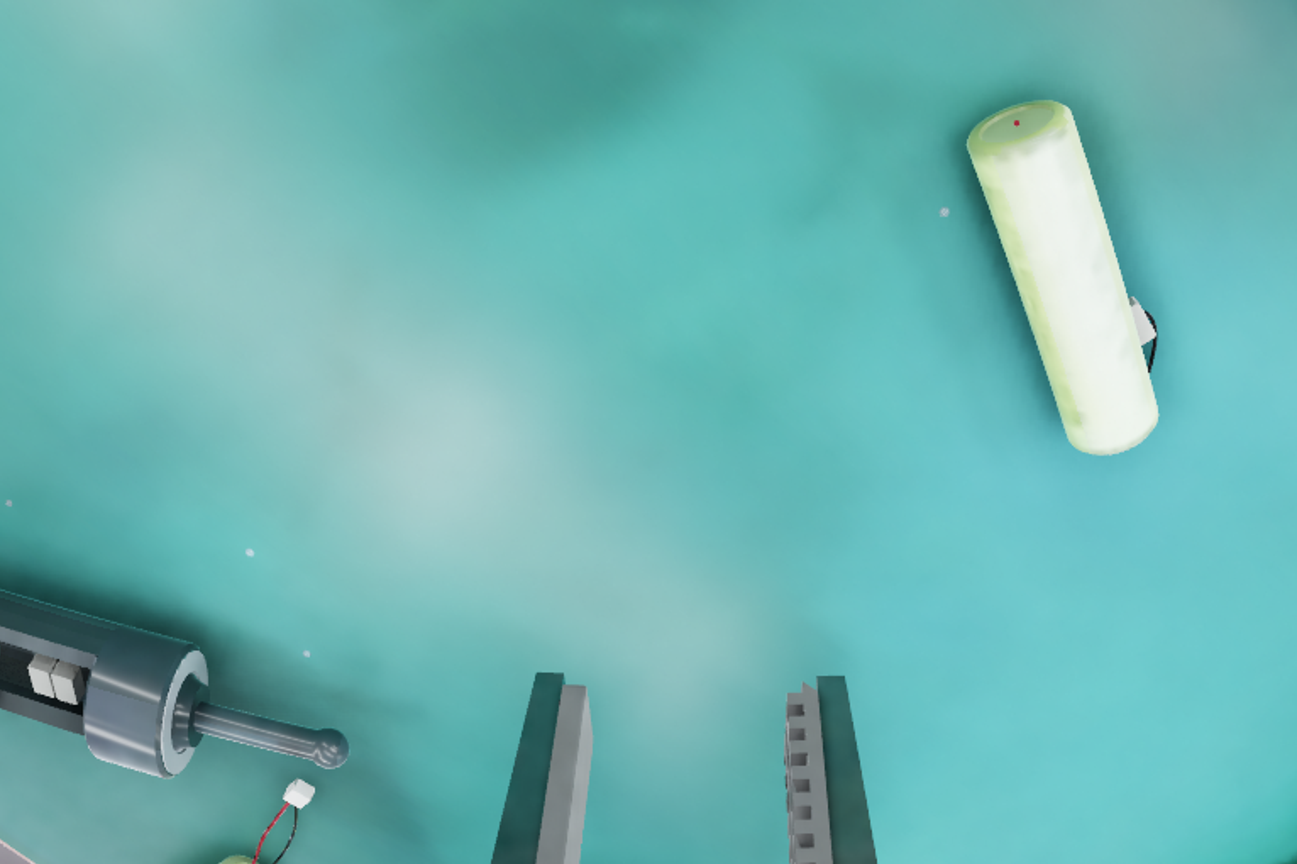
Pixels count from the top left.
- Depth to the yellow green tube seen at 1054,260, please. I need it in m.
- about 0.140 m
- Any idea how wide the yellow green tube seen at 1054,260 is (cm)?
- about 1.4 cm
